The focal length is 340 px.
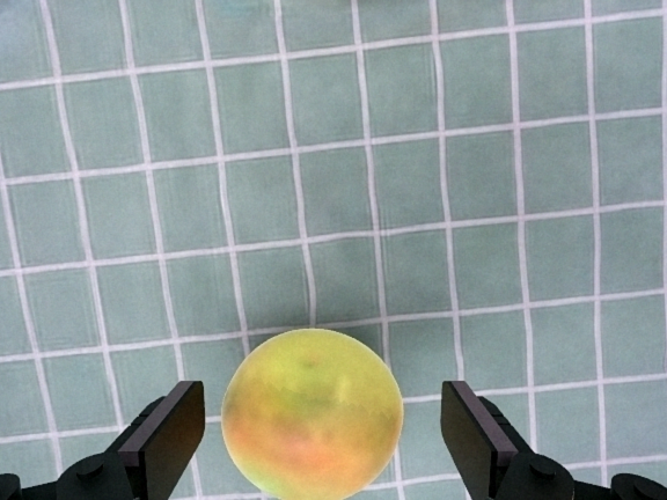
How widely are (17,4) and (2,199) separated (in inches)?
3.83

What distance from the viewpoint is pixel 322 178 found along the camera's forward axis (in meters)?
0.174

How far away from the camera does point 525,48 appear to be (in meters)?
0.169

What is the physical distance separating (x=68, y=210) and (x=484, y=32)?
232mm

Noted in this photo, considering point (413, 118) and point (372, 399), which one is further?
point (413, 118)

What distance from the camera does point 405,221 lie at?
175mm

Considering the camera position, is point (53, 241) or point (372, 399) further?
point (53, 241)

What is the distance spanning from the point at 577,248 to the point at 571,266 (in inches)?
0.40

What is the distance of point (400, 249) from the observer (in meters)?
0.176

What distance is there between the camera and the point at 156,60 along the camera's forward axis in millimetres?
168

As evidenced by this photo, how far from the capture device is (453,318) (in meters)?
0.179

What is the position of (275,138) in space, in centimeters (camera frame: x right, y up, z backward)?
(-3.0, 5.8, -17.3)

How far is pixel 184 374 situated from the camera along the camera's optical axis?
0.186 m

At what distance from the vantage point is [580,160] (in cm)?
17.3

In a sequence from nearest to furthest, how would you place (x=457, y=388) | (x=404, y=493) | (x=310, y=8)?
(x=457, y=388) < (x=310, y=8) < (x=404, y=493)

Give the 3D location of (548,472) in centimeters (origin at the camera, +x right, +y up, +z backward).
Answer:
(4.6, -4.8, -7.3)

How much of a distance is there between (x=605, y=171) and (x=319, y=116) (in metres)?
0.150
